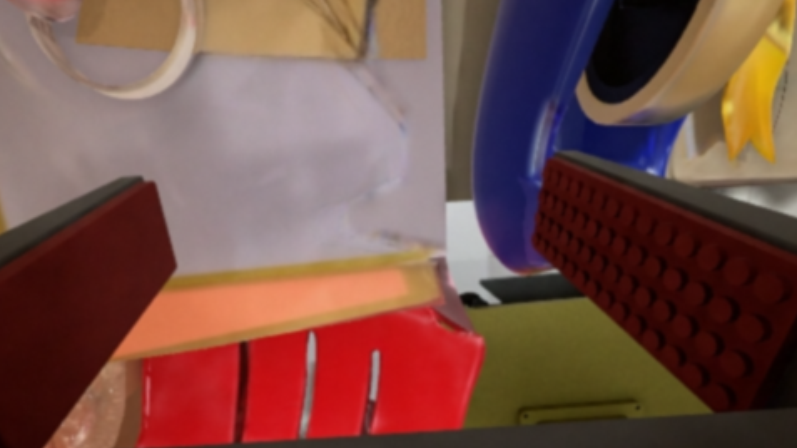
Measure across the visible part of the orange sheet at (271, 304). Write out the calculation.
Physical size ~ 3.9 cm
Edge pixels: (267, 276), (276, 334)
Size in the image = sqrt((276 - 267)**2 + (334 - 276)**2) = 59 px
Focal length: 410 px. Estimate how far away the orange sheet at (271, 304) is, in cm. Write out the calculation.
Depth = focal length * physical size / size in the image = 410 * 3.9 / 59 = 27.1 cm
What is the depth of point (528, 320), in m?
0.586
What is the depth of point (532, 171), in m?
0.179
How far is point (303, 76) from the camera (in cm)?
22.6
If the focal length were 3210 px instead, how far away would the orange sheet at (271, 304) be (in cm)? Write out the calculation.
Depth = focal length * physical size / size in the image = 3210 * 3.9 / 59 = 212.2 cm
